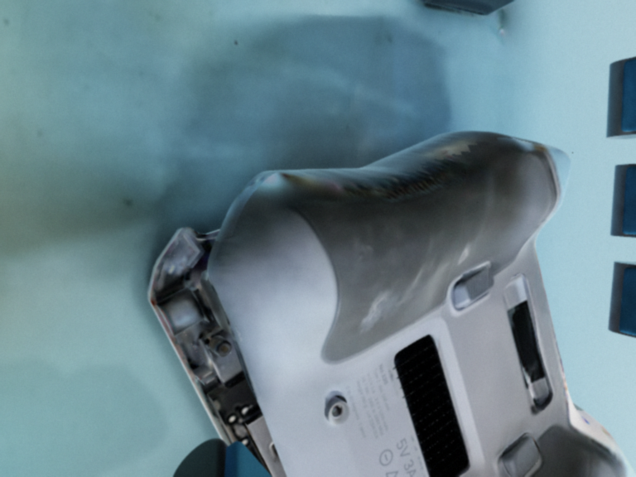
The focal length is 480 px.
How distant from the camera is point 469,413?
16.1cm

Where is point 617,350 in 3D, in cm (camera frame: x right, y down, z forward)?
(17.0, 6.4, 27.3)

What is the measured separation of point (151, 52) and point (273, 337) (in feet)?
0.313

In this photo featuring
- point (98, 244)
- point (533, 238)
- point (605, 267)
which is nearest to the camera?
point (98, 244)

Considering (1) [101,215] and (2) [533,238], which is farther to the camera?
(2) [533,238]

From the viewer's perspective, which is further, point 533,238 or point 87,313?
point 533,238

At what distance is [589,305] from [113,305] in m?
0.239

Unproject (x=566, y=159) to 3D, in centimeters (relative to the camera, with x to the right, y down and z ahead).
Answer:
(7.9, -2.5, 15.3)

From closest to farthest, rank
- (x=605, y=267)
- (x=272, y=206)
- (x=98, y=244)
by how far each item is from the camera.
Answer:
(x=272, y=206) < (x=98, y=244) < (x=605, y=267)

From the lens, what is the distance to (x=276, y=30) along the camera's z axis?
170mm

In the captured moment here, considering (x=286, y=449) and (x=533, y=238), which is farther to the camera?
(x=533, y=238)

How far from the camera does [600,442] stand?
180 mm

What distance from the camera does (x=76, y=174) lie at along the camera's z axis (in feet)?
0.453

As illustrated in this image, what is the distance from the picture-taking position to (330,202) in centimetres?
11.7

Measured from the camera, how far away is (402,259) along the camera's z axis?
12.3 cm

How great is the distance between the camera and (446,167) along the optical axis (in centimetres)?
13.8

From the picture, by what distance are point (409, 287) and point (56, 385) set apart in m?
0.102

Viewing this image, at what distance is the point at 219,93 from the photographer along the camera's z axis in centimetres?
16.0

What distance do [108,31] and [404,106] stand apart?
113 mm

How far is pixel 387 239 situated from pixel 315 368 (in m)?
0.044

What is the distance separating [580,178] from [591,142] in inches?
0.92

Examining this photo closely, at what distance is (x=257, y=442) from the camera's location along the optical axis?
0.145 meters

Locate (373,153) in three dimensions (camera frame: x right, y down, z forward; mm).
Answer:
(22, -34, 191)
